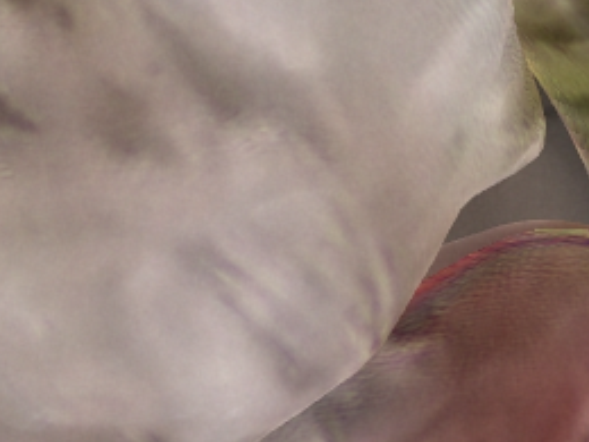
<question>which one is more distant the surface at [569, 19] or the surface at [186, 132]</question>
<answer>The surface at [569, 19]</answer>
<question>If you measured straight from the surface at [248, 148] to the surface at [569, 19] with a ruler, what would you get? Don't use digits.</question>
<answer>One hundred eleven millimetres</answer>
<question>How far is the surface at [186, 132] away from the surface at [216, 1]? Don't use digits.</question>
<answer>Twenty-two millimetres</answer>
